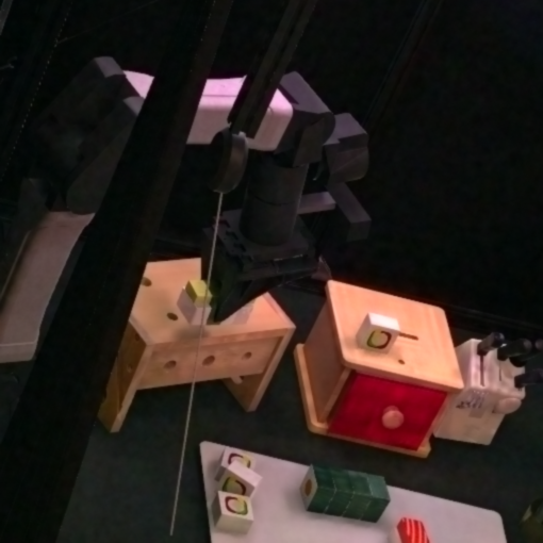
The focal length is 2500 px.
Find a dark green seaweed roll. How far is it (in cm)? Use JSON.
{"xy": [369, 512], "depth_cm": 272.7}
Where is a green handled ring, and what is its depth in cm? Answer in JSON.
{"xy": [530, 523], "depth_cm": 282.8}
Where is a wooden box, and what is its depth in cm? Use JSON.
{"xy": [413, 400], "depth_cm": 282.5}
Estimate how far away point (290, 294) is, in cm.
305.3
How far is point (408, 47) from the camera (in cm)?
288.0
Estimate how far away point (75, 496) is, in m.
2.591
